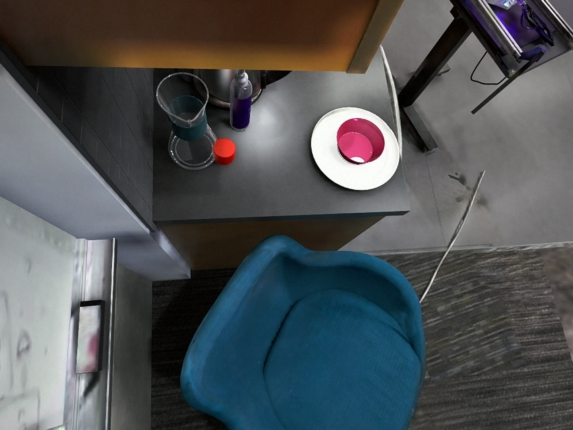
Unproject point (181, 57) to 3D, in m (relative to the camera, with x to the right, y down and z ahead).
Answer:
(-0.089, -0.133, 0.302)

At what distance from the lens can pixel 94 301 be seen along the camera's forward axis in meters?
0.724

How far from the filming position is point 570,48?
1284mm

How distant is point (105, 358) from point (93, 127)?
1.639 ft

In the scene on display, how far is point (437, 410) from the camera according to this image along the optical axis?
61.54 inches

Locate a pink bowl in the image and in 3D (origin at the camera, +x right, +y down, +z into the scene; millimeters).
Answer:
(356,133), at (178, -207, 906)

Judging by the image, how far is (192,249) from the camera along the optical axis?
1.146 m

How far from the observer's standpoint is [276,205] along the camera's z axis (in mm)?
826

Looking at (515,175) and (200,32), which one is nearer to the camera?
(200,32)

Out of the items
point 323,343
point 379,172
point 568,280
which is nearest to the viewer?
point 379,172

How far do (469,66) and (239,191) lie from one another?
1.993 m

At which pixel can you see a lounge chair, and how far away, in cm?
(311, 343), 117.2 cm

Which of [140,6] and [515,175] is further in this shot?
[515,175]

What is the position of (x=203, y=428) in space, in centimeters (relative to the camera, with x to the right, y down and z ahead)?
(-32.9, 84.3, 141.4)

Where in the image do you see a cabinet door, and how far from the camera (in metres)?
(382, 15), 0.277 metres

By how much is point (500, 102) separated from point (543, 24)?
92.9cm

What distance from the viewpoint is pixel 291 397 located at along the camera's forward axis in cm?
112.0

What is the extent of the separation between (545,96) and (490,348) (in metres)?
1.569

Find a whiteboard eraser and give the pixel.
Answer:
(86,348)

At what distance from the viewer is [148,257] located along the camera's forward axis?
102.4cm

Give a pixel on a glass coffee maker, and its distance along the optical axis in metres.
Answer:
(200, 140), 0.743 metres

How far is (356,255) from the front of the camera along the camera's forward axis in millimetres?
1119

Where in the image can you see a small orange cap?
(220, 152)
